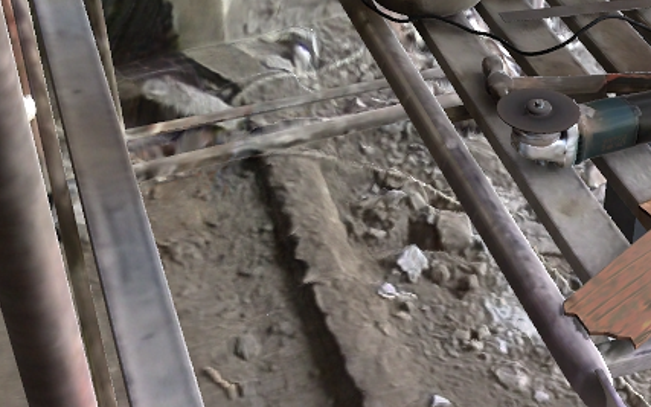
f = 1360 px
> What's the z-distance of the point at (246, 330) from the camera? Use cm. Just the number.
275
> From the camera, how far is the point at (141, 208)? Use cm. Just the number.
175
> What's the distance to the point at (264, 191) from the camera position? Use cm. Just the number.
308
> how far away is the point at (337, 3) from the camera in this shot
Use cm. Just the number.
365
